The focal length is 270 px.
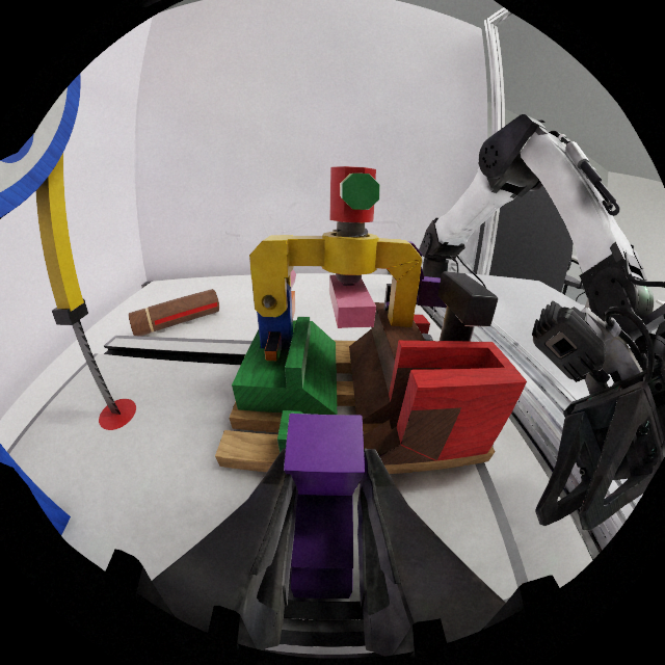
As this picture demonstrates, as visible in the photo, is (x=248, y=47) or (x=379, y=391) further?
(x=248, y=47)

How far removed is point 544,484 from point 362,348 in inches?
8.83

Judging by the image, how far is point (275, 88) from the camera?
0.492 metres

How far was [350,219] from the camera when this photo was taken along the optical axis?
0.133m

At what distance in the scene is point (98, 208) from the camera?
421 mm

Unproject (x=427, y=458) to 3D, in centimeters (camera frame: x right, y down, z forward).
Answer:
(4.8, 6.4, 12.1)

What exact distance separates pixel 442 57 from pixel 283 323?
934 millimetres

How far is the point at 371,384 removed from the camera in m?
0.164

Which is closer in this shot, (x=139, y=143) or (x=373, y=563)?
(x=373, y=563)

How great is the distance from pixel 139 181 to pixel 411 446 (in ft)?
2.891

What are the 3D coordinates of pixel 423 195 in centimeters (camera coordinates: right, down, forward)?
(26.2, -39.3, 68.2)

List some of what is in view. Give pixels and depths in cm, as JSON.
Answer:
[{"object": "pink block", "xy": [352, 310], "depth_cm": 13.9}, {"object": "log", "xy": [200, 300], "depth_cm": 43.8}, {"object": "dark brown block", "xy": [415, 372], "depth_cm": 10.6}, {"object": "black rectangular block", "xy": [455, 286], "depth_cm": 13.4}, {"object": "purple angular block", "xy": [318, 552], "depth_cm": 8.0}, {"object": "yellow bracket", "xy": [322, 250], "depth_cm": 14.7}]

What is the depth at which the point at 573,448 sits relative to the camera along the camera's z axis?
4.39 inches

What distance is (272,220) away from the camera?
67.5 cm

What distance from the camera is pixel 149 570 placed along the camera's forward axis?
6.6cm

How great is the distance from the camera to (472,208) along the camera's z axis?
0.381 m

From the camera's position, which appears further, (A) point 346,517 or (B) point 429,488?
(B) point 429,488

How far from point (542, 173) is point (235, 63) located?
2.509ft
